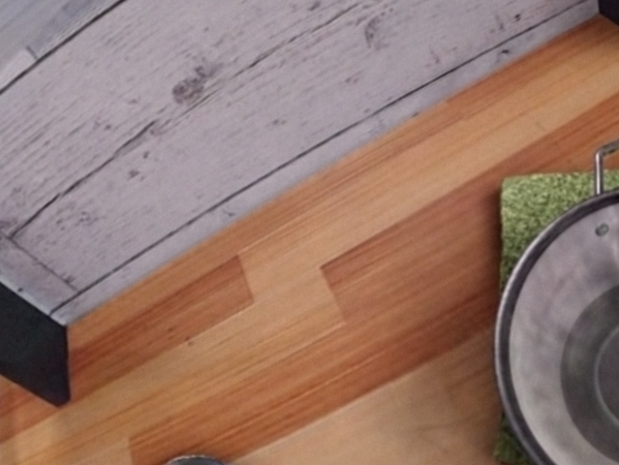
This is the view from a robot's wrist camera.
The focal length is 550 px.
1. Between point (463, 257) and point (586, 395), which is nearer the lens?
point (586, 395)
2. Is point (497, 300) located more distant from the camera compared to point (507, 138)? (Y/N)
N
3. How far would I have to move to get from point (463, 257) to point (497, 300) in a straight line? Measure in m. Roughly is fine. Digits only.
0.02
